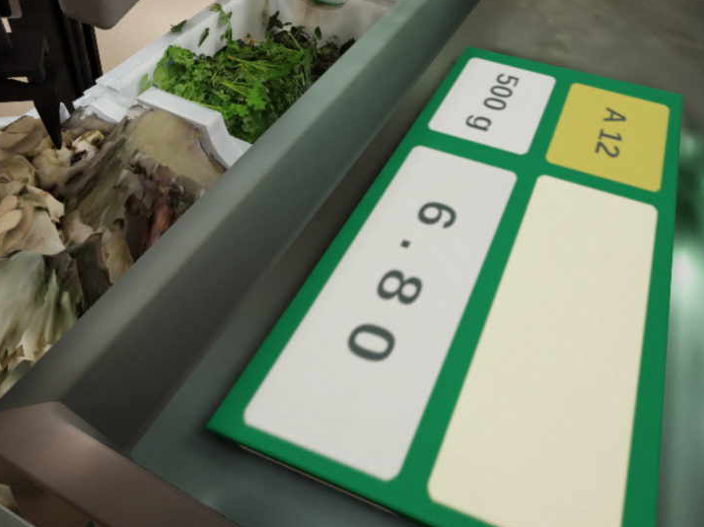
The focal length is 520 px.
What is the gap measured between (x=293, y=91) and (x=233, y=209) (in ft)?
1.981

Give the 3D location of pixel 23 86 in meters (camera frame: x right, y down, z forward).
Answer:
(-0.278, -0.150, 0.439)

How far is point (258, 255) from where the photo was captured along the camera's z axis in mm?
253

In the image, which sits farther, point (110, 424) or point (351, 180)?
point (351, 180)

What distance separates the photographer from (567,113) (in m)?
0.345

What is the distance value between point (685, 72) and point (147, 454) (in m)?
0.450

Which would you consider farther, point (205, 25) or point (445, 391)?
point (205, 25)

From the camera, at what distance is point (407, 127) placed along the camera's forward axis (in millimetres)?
343

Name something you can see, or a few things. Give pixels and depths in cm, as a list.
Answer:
- green price sign (521,314): 24.4 cm
- green cilantro sprig (281,72): 78.2 cm
- white box (177,107): 55.8 cm

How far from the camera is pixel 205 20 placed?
0.778 m

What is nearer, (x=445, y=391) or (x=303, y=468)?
(x=303, y=468)

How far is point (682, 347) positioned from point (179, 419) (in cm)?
23.3

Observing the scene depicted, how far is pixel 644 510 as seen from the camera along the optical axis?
19.3 centimetres

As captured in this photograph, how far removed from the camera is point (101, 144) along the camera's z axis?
1.953ft

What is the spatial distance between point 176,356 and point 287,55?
0.701m

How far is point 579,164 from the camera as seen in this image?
31.4 cm

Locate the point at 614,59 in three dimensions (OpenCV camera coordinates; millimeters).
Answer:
(207, -160, 408)

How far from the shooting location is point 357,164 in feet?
1.041
